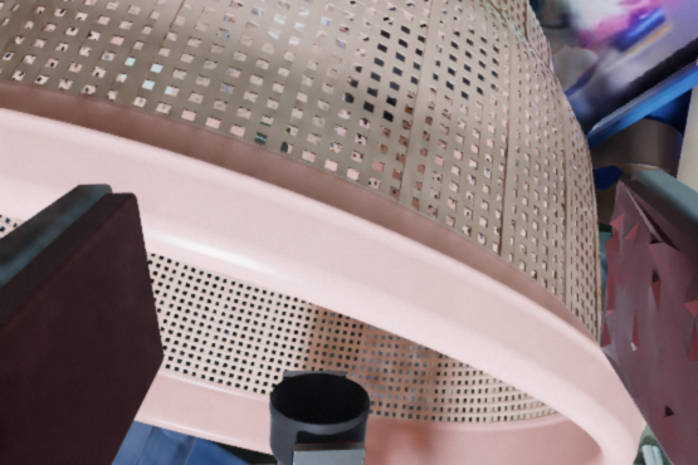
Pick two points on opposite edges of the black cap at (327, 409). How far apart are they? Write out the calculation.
Real span: about 3.5 cm
Edge pixels: (270, 429), (369, 395)
Apparent span = sqrt((369 - 270)^2 + (429 - 395)^2) = 105 px
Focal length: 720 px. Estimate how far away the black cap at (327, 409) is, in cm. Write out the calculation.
Depth = focal length * real span / apparent span = 720 * 3.5 / 105 = 24.0 cm
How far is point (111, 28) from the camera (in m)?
0.191
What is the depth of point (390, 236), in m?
0.170
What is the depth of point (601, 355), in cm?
21.6
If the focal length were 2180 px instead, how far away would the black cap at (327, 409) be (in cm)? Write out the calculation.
Depth = focal length * real span / apparent span = 2180 * 3.5 / 105 = 72.7 cm
